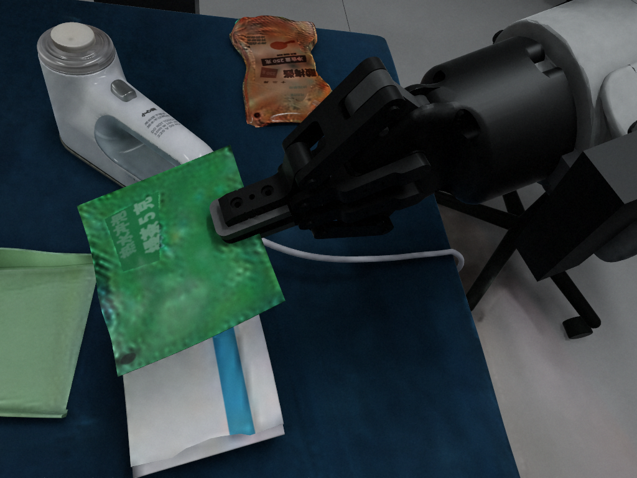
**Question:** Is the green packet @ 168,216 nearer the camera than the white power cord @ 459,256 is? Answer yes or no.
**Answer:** yes

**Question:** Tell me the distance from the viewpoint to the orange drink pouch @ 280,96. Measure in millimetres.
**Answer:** I'd say 483 mm.

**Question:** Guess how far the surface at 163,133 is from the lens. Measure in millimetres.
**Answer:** About 320 mm from the camera.

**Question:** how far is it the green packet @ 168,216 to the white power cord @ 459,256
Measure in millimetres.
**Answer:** Estimated: 300 mm.

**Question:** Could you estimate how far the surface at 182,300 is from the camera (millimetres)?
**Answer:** It's about 210 mm away.

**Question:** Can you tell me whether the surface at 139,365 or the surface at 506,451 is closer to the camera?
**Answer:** The surface at 139,365 is closest.

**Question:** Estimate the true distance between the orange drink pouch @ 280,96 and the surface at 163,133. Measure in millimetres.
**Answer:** Looks like 196 mm.

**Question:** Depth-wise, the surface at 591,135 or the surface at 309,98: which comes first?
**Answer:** The surface at 591,135.

